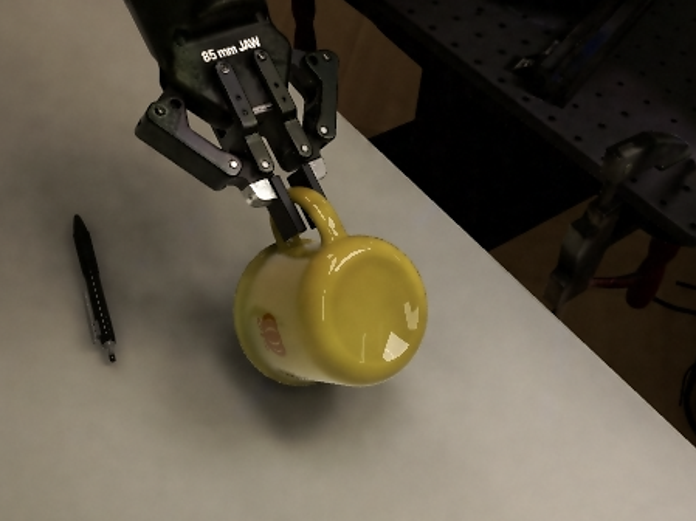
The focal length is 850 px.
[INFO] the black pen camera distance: 56.0 cm
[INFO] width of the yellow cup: 12.1 cm
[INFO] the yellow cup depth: 46.8 cm
